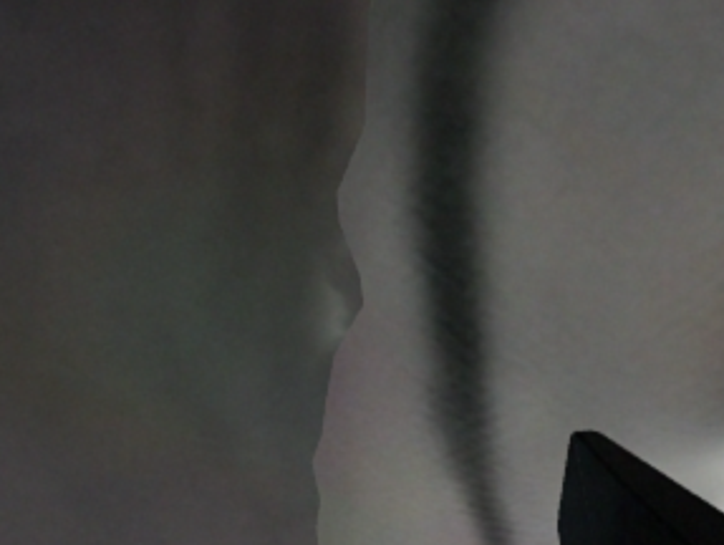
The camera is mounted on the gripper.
Tell me the distance from the viewpoint to the point at column 548, row 518. Give it in mm. The camera depth at the point at column 548, row 518 is 199 millimetres.
The point at column 578, row 372 or the point at column 576, row 94, farther from camera? Of the pair the point at column 578, row 372 and the point at column 576, row 94, the one farther out is the point at column 578, row 372.
What's the straight distance from the point at column 576, row 94 over to the point at column 548, row 518? Give it in mm. The estimated distance from the point at column 548, row 518 to the point at column 576, row 94 is 95 millimetres.
Is the point at column 102, row 480 more distant from the camera than 80 millimetres? Yes or no? yes
Tell me how far into the scene the point at column 281, row 124 sits, measured from the camera. Give it in mm. The z-distance from the camera to the point at column 281, row 124 is 134 millimetres.
